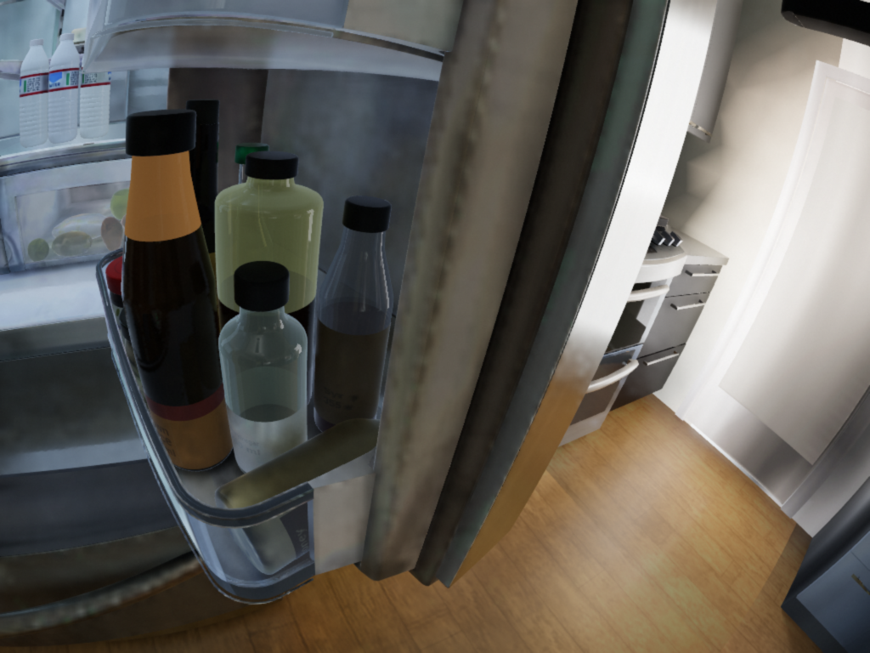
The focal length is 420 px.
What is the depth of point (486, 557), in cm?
120.8
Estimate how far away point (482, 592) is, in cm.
109.5
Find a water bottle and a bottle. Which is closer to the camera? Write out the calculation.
Water bottle: pixel (33, 77), depth: about 40.2 cm
Bottle: pixel (348, 354), depth: about 27.8 cm
Depths: 27.8 < 40.2
Closer to the camera: bottle
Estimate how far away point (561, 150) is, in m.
0.132
